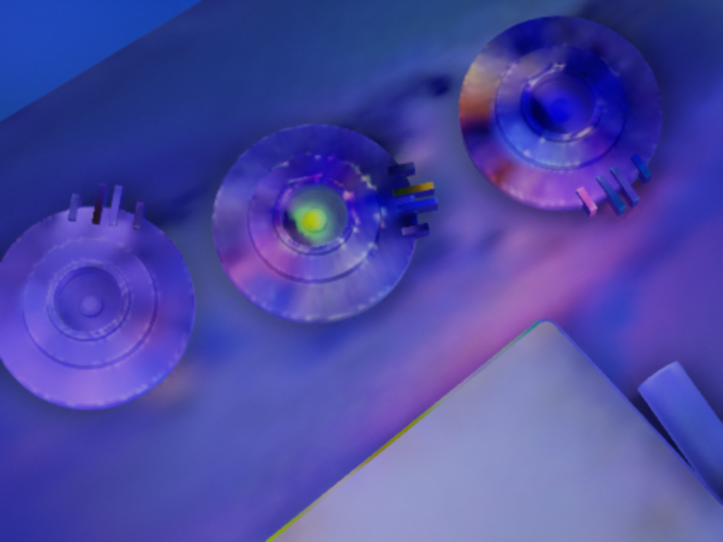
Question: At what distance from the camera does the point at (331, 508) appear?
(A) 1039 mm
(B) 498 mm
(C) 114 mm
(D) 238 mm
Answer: B

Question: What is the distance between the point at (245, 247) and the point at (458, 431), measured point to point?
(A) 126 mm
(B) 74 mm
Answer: B

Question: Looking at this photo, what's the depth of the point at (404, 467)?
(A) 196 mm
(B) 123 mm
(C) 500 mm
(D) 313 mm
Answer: C

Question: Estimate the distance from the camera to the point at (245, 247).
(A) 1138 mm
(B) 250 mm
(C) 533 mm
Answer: C

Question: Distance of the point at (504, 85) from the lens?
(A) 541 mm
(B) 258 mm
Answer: A

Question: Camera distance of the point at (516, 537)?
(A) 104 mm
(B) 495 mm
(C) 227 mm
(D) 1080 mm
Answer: B

